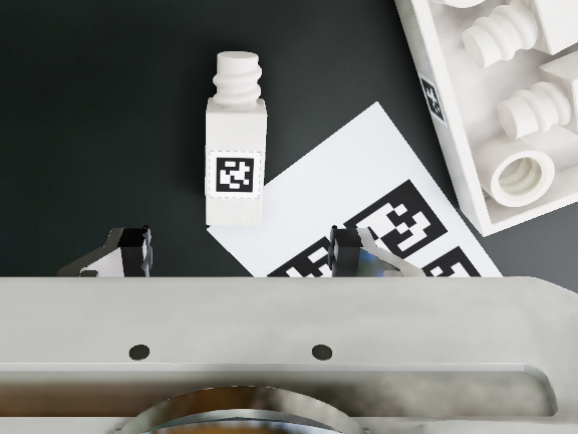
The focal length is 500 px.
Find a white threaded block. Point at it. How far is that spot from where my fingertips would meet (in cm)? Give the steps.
Where the fingertips would meet: pixel (240, 242), depth ≈ 20.6 cm
White threaded block: pixel (228, 111), depth ≈ 24.6 cm
Ahead = object depth - fingertip depth = 24.6 - 20.6 = 4.0 cm
Right of the fingertips ≈ -0.6 cm
Down from the fingertips ≈ -6.3 cm
Distance = √(ahead² + right² + down²) = √(4.0² + (-0.6)² + (-6.3)²) = 7.5 cm
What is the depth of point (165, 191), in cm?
29.6
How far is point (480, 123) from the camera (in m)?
0.27
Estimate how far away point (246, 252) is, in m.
0.32
